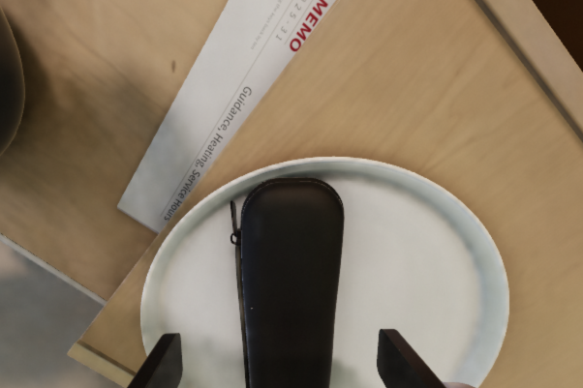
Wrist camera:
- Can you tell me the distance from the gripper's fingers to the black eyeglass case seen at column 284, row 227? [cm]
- 5.2 centimetres
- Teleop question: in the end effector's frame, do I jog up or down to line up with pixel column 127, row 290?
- Down
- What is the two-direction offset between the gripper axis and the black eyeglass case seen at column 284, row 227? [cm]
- Right by 0.2 centimetres and up by 4.9 centimetres
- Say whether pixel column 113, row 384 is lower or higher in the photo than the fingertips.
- Lower
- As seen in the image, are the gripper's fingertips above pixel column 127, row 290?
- No
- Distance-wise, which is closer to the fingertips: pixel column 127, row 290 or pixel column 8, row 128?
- Pixel column 127, row 290
